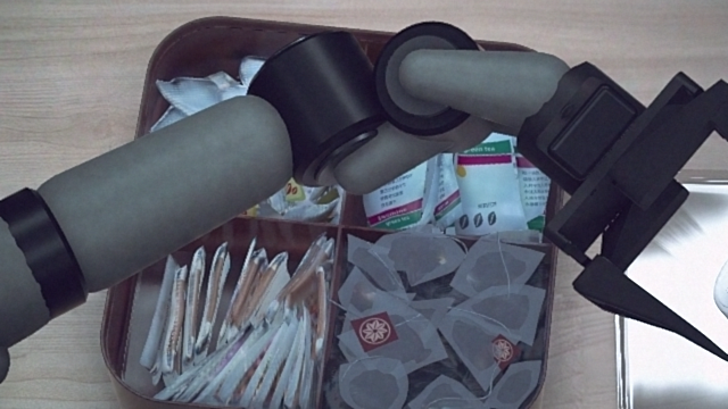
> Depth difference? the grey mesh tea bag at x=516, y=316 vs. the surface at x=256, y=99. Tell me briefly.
Around 0.2 m deeper.
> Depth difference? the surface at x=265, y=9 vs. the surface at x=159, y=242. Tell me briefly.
Around 0.4 m deeper.
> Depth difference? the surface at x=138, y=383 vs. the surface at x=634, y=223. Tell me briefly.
Around 0.3 m deeper.
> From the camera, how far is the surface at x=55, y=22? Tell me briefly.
The camera is 1.7 m from the surface at x=55, y=22.
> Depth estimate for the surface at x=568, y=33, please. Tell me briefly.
It's about 1.6 m away.
